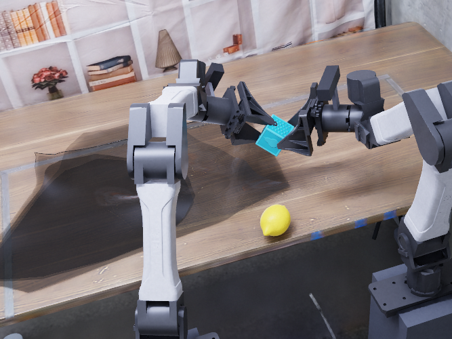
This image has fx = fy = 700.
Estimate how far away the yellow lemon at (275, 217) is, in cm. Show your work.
Physical span ≈ 6.5 cm
Opposite edges: (275, 204), (275, 235)
Apparent span = 235 - 204 = 31 px
Distance = focal length · physical span / apparent span = 700 · 6.5 / 31 = 146.8 cm
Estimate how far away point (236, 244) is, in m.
1.463
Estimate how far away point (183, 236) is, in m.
1.491
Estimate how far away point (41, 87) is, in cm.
190.6
